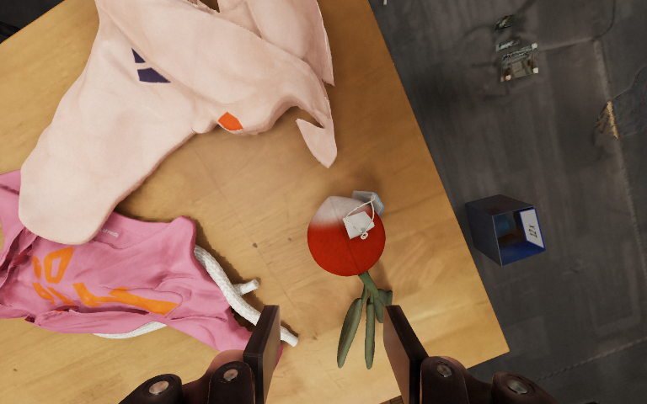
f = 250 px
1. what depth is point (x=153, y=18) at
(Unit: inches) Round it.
Roughly 8 inches
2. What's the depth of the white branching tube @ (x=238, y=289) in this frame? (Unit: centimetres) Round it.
Roughly 30 centimetres
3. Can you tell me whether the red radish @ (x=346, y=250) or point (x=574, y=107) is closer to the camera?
The red radish @ (x=346, y=250)
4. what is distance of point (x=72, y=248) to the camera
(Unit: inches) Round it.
Roughly 10 inches
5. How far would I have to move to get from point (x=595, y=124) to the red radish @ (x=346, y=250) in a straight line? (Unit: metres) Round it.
Roughly 1.55 metres
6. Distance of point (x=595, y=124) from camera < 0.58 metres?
No
